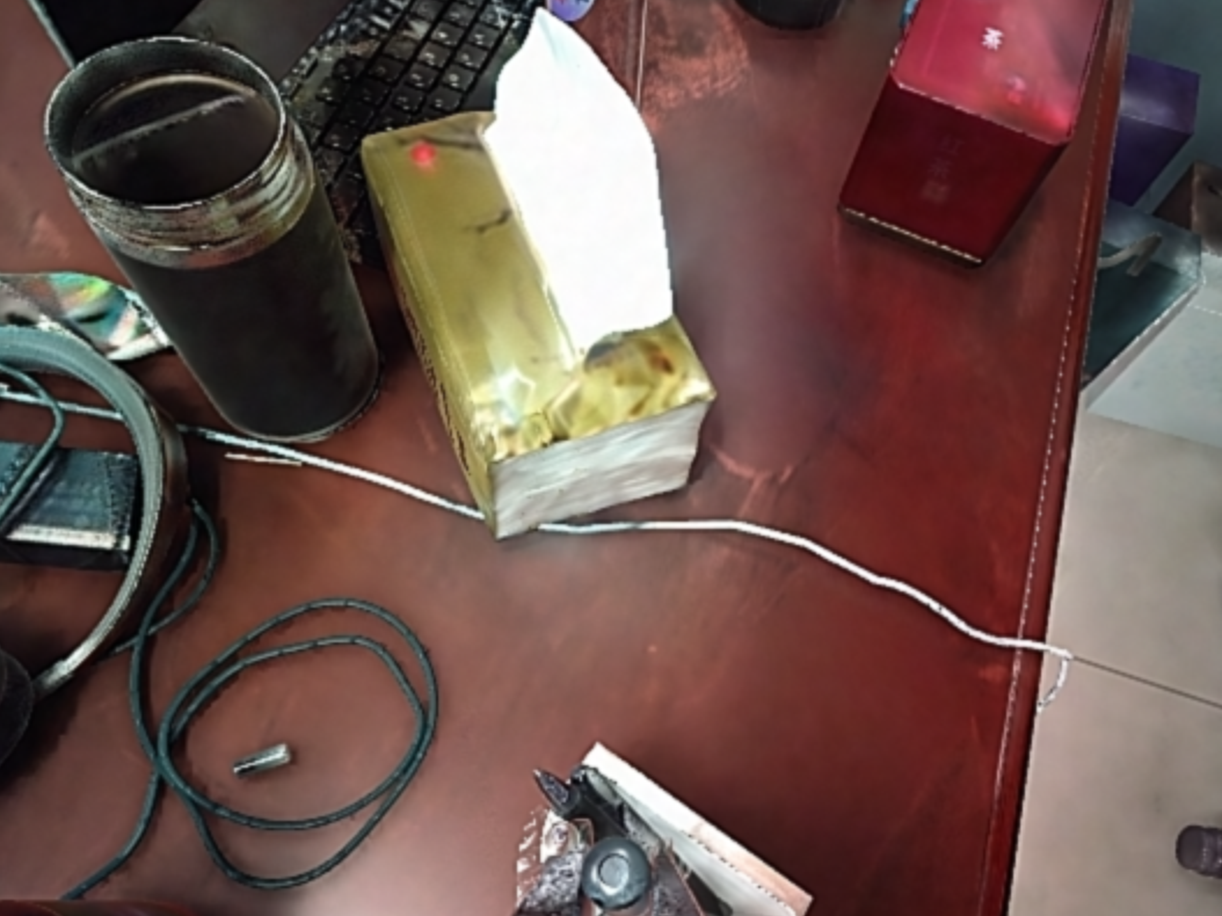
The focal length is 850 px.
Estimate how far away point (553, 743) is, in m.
0.377
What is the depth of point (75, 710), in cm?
35.6
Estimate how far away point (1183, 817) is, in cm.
113.0
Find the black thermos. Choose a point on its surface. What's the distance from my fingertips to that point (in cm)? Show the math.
Where the fingertips would meet: pixel (623, 868), depth ≈ 12.5 cm
Black thermos: pixel (249, 265), depth ≈ 30.5 cm
Ahead = object depth − fingertip depth = 30.5 − 12.5 = 18.0 cm
Right of the fingertips ≈ -14.5 cm
Down from the fingertips ≈ -15.2 cm
Straight-line distance = √(ahead² + right² + down²) = √(18.0² + (-14.5)² + (-15.2)²) = 27.7 cm
